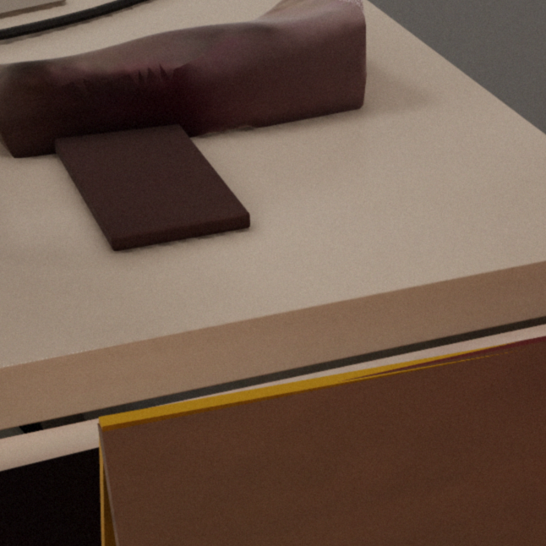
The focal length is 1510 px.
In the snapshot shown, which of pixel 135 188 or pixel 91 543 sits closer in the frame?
pixel 91 543

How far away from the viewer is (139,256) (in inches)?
16.34

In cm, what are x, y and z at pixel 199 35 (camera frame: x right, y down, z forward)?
(-2.3, -7.6, 48.8)

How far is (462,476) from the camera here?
27.5 centimetres

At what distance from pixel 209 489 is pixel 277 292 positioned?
145mm

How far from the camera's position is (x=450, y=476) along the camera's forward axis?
27.4 centimetres

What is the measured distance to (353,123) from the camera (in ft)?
1.624

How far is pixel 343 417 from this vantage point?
0.260 m

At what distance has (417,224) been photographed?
1.406ft

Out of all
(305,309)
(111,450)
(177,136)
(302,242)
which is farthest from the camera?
(177,136)

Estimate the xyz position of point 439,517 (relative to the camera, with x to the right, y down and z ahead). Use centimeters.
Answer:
(3.1, 4.5, 27.6)

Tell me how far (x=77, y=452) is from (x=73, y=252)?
0.079m

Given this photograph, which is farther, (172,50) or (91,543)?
(172,50)

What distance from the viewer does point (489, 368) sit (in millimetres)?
270

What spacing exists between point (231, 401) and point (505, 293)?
17.4cm

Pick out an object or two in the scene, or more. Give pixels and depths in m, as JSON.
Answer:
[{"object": "bag", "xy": [302, 42], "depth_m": 0.487}, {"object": "thin rectangular panel", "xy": [142, 192], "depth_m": 0.439}]

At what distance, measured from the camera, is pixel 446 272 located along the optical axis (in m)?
0.402

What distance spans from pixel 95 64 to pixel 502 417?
0.245 metres
